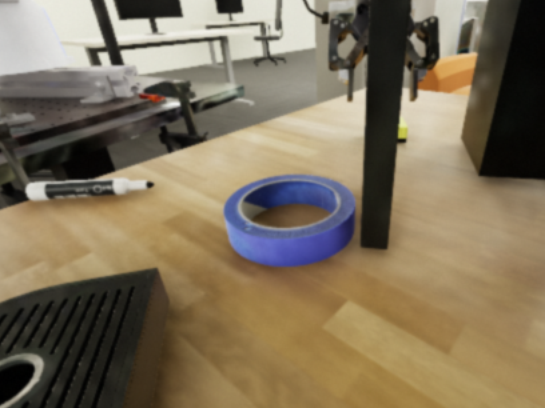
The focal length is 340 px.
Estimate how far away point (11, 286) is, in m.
0.231
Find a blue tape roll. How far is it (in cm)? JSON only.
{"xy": [321, 235], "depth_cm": 23.0}
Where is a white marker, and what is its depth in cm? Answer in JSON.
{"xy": [70, 187], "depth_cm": 32.8}
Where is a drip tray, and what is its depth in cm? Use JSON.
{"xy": [144, 355], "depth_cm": 15.5}
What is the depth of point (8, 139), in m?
0.365
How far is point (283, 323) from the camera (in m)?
0.196
